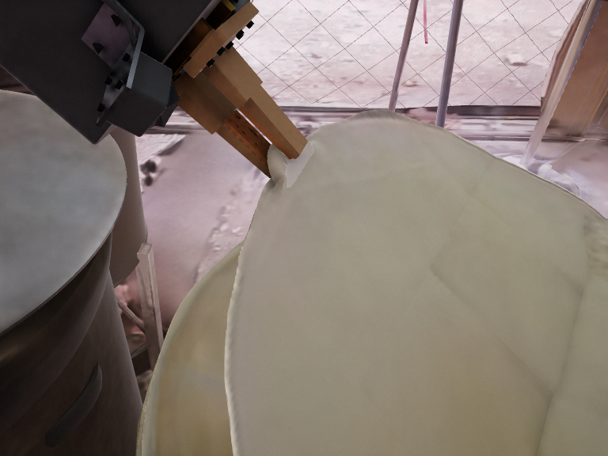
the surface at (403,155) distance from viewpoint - 36 cm.
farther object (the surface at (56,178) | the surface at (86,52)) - The surface at (56,178).
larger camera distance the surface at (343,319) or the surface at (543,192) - The surface at (543,192).
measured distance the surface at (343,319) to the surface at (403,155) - 15 cm.
